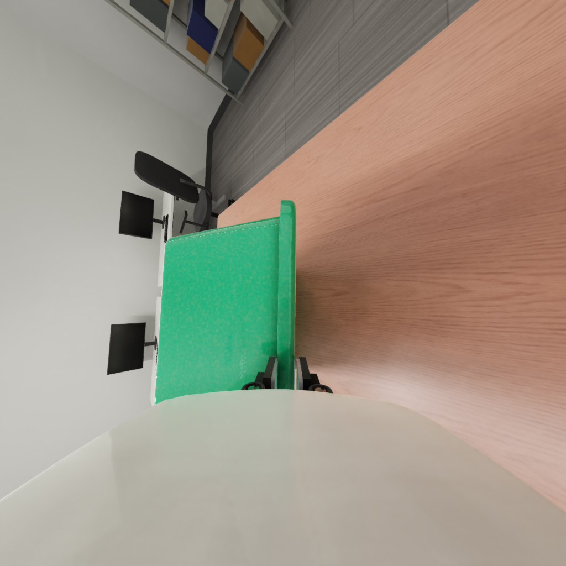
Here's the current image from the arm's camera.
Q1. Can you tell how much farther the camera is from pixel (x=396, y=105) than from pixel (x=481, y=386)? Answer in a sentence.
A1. Behind pixel (x=481, y=386), at a greater camera distance, sits pixel (x=396, y=105), by 105 mm.

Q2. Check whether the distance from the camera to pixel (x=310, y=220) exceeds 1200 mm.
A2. no

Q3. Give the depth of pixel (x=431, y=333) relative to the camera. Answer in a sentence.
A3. Looking through the camera, pixel (x=431, y=333) is about 297 mm away.

